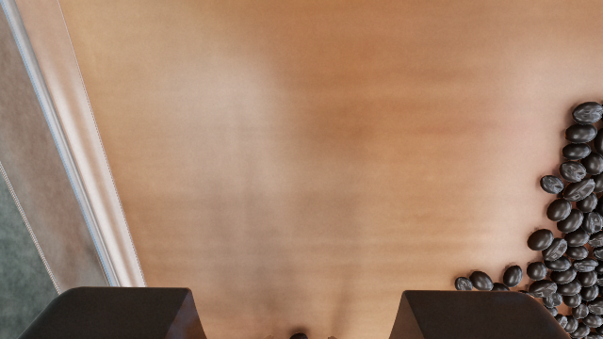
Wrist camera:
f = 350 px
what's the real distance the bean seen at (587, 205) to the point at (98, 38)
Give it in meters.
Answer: 0.174 m
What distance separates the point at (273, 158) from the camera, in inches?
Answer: 4.8 in
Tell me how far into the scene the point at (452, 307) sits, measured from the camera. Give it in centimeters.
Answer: 4.8 cm
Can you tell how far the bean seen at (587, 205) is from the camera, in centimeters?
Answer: 12.4 cm
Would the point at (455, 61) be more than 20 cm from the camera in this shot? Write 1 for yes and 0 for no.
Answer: 0
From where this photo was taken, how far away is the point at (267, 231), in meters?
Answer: 0.134 m
